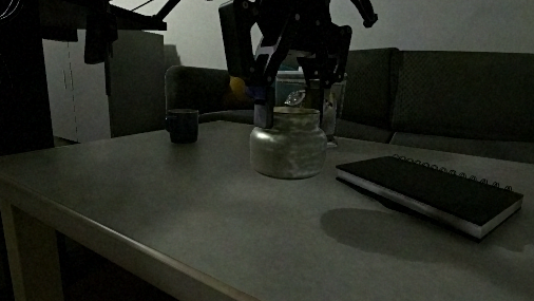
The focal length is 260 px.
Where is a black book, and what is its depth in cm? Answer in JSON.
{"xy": [392, 176], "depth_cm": 34.0}
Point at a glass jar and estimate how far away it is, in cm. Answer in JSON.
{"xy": [289, 142], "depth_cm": 22.6}
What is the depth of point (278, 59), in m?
0.222
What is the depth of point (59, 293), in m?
0.451
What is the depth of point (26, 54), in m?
0.525
